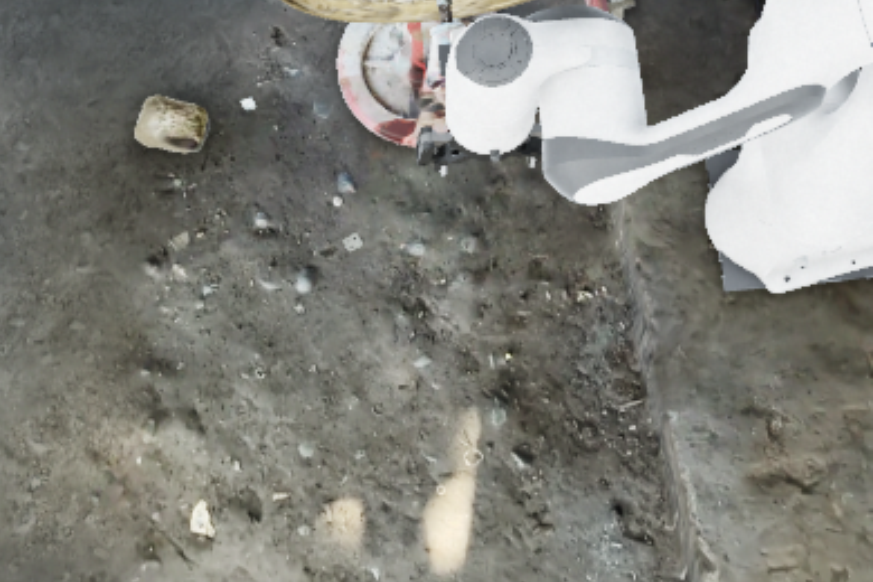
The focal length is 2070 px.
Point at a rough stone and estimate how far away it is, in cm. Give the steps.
Location: (175, 117)
Edge pixels: (138, 117), (207, 134)
Apparent size = √((207 - 138)² + (134 - 117)²) = 71 px
True size ≈ 9.1 cm
Distance = focal length × true size / apparent size = 2070 × 9.1 / 71 = 265.3 cm
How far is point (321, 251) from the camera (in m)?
2.581
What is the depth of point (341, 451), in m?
2.506
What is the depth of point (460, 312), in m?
2.534
